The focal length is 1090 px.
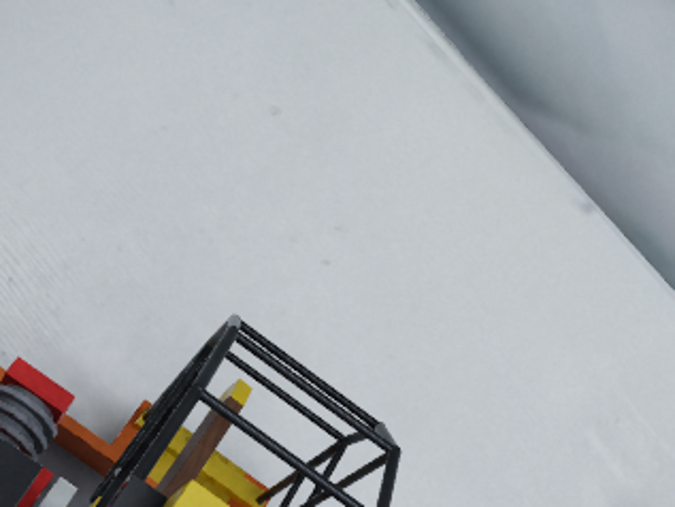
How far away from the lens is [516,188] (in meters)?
0.769

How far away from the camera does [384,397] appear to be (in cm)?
65.4

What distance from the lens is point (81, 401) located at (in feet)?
1.900

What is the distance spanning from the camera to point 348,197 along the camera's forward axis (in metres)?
0.706

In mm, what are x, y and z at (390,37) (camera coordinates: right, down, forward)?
(39, -156, 782)

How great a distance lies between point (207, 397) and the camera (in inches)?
13.06

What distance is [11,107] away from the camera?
635 mm

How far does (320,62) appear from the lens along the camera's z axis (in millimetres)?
745

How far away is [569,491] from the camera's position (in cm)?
67.9

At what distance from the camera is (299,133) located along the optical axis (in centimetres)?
71.2
